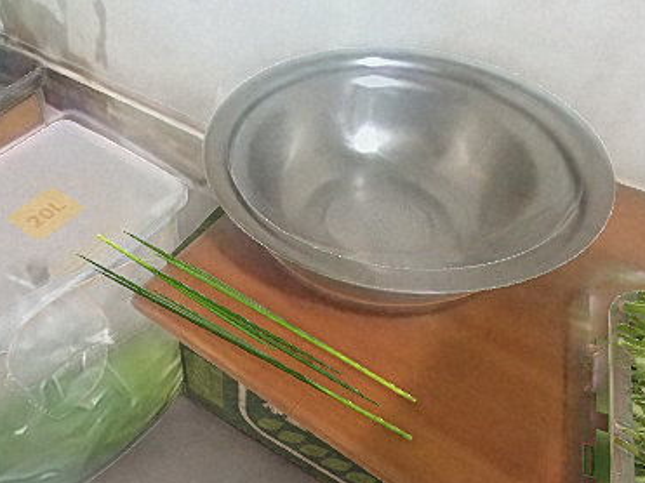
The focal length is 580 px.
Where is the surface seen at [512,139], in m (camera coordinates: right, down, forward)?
(0.176, -0.098, 0.640)

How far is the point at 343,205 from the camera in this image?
24.71 inches

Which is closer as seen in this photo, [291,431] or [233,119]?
[233,119]

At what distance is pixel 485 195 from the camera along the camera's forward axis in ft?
2.129

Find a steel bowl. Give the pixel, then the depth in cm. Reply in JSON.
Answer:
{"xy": [336, 157], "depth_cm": 68.3}

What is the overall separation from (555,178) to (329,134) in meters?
0.229

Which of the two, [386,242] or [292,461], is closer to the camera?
[386,242]

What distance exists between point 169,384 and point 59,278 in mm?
204

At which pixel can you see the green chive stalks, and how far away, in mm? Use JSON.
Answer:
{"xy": [221, 311], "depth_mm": 513}

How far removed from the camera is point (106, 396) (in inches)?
25.43

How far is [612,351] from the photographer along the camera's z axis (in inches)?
18.89

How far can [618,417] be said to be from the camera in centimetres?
44.1

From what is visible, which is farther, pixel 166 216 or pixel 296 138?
pixel 166 216

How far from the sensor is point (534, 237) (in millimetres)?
570

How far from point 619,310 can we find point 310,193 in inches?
11.36

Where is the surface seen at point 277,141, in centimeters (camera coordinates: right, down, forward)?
(-5.4, -10.8, 64.6)

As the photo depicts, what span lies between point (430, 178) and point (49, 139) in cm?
62.4

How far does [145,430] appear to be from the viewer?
708 millimetres

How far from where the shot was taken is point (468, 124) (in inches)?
26.36
